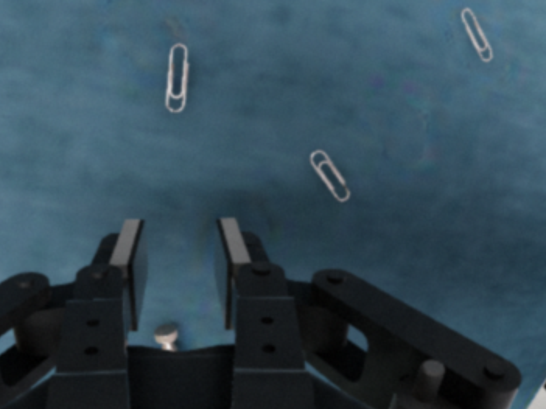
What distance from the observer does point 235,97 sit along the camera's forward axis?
0.616ft

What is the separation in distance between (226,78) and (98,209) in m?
0.080

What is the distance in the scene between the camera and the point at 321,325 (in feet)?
0.374

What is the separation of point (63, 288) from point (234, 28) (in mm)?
123

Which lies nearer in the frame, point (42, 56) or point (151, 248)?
point (42, 56)

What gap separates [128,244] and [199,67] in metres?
0.086

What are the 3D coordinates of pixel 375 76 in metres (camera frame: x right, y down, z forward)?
(0.047, -0.056, 0.197)

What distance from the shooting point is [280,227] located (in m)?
0.212

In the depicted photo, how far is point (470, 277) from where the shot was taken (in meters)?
0.246

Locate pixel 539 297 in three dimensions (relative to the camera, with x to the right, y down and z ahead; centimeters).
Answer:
(17.7, 6.2, 26.7)

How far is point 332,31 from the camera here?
0.186 m

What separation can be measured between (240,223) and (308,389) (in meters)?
0.144

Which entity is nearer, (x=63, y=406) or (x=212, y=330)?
(x=63, y=406)

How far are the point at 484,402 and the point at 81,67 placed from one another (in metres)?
0.178

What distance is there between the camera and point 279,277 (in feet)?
0.378

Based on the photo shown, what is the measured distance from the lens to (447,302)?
24.9 cm

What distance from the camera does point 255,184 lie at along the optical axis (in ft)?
0.664

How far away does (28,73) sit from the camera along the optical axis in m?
0.166

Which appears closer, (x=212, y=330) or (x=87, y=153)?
(x=87, y=153)

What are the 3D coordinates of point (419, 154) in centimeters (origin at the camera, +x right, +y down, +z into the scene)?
(7.1, -2.3, 21.3)

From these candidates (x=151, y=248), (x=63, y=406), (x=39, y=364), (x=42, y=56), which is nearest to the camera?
(x=63, y=406)

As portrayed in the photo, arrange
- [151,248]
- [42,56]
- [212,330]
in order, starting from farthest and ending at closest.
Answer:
[212,330] > [151,248] > [42,56]
